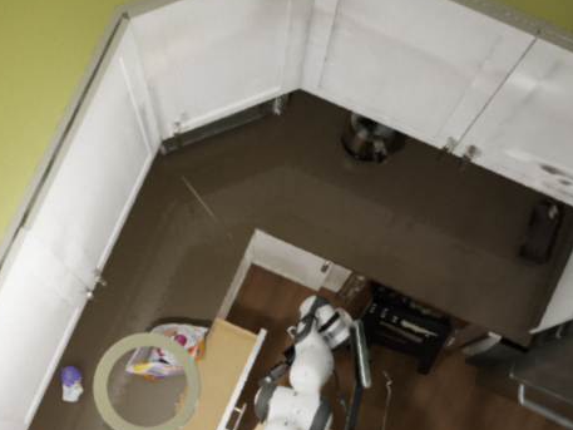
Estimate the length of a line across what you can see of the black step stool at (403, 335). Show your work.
True size ≈ 33.2 cm
Edge pixels: (361, 314), (438, 353)
Size in the image = √((438 - 361)² + (353 - 314)²) = 86 px
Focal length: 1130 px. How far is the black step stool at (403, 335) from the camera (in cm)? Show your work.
Depth = focal length × true size / size in the image = 1130 × 33.2 / 86 = 436.2 cm
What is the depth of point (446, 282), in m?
3.539
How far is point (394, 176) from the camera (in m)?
3.581
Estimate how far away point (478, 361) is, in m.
4.262
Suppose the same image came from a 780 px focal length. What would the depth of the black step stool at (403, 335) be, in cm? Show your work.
Depth = focal length × true size / size in the image = 780 × 33.2 / 86 = 301.1 cm
